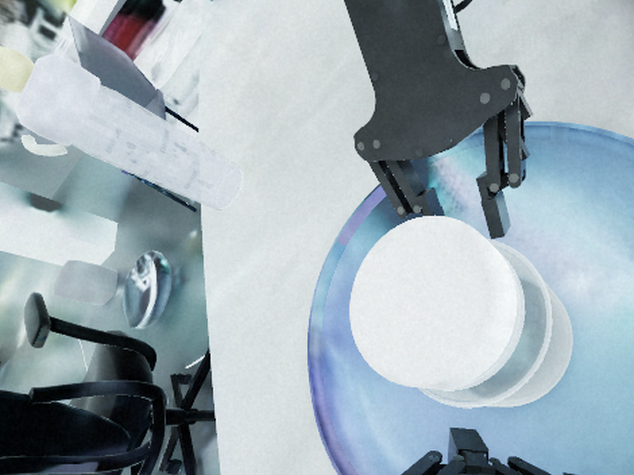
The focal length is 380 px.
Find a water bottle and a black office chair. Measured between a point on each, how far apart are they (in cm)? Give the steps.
Water bottle: pixel (126, 130), depth ≈ 36.9 cm
Black office chair: pixel (0, 441), depth ≈ 91.7 cm
Gap in the image plane ≈ 85.3 cm
Depth gap = 91.7 − 36.9 = 54.8 cm
Total distance = √(gap in the image plane² + depth gap²) = √(85.3² + 54.8²) = 101.4 cm
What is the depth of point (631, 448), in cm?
17.3
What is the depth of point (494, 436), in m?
0.214
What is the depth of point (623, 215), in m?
0.198
